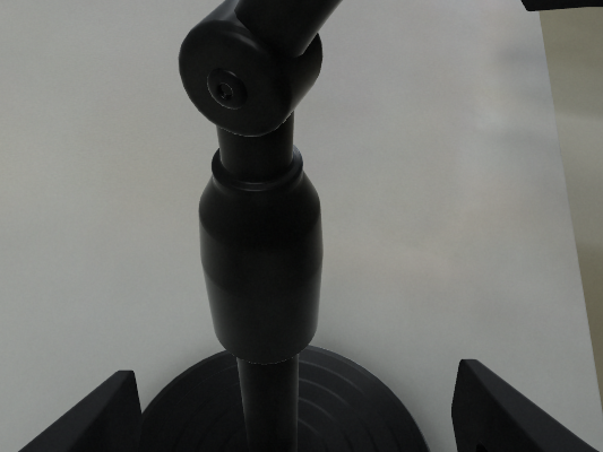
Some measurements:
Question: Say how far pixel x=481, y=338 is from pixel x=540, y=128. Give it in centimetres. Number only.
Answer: 16.3

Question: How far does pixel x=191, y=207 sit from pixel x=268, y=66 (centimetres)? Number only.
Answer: 24.3

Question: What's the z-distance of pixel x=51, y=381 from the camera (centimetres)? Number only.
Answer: 24.0

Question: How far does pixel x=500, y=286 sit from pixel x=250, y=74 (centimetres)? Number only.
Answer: 23.0

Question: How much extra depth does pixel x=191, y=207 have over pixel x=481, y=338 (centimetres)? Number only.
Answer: 5.3

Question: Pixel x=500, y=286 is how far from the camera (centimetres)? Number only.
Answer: 27.7

